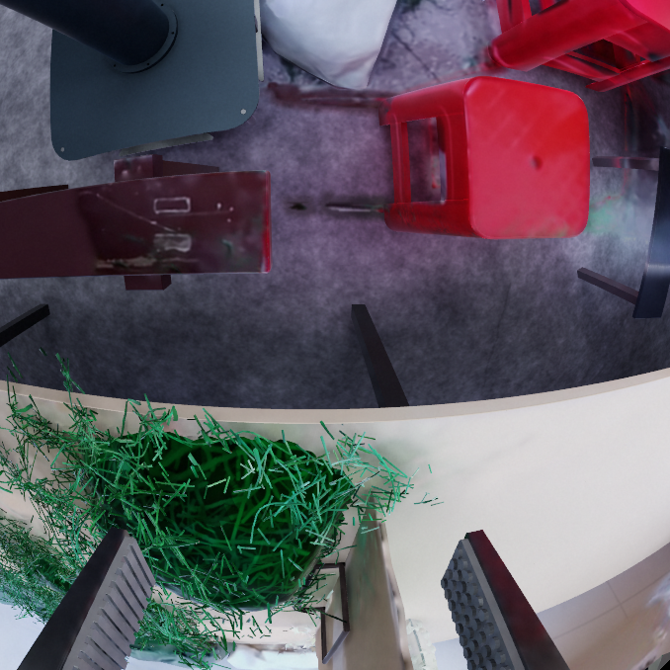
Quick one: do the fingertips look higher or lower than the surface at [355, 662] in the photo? higher
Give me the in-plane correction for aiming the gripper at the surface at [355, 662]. right 5.0 cm / down 29.4 cm
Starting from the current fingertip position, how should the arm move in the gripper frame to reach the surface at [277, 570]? left 2.1 cm / down 21.1 cm / forward 12.6 cm
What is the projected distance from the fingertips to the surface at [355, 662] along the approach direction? 5.7 cm
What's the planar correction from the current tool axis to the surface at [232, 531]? left 5.7 cm / down 16.0 cm
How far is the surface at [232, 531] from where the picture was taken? 24.7 cm
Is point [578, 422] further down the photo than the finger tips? no
